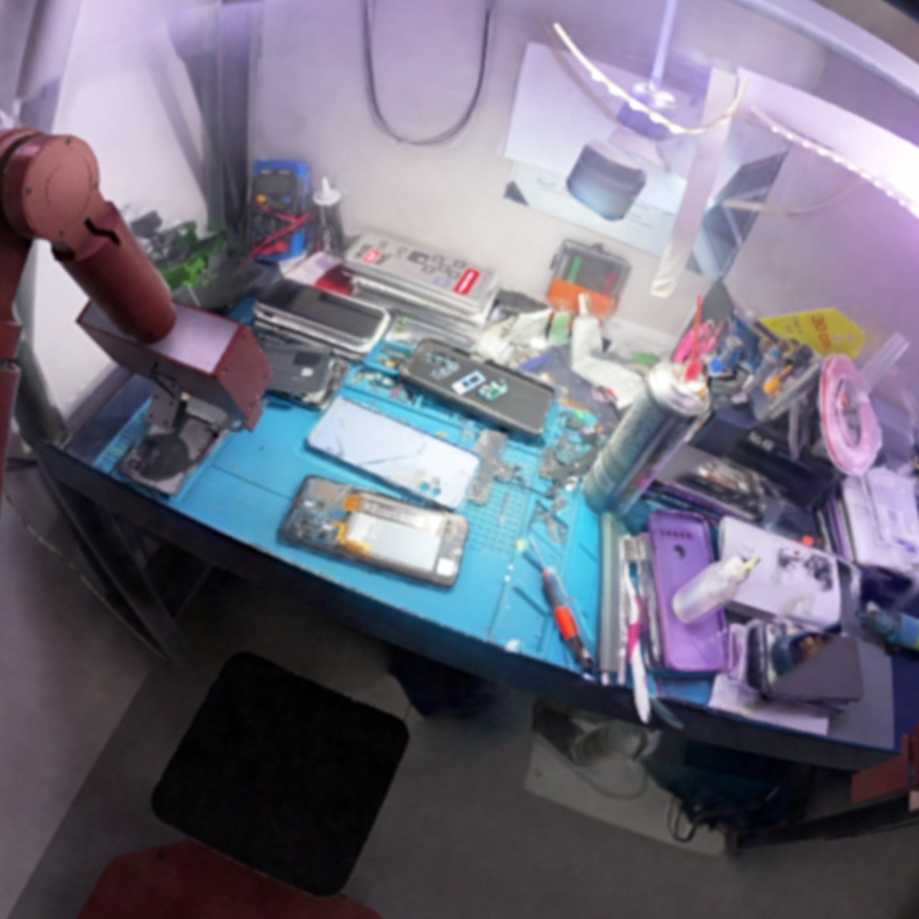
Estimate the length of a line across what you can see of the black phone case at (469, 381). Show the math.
Real size ≈ 17.1 cm
Edges: (408, 356), (548, 414)
Size in the image = √((548 - 408)² + (414 - 356)²) = 152 px
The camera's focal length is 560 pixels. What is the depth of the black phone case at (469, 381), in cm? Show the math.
Depth = focal length · real size / size in the image = 560 · 17.1 / 152 = 63.0 cm
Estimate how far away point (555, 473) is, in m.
0.554
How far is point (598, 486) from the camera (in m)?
0.515
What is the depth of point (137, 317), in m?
0.329
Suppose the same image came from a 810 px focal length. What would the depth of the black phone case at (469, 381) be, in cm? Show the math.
Depth = focal length · real size / size in the image = 810 · 17.1 / 152 = 91.1 cm
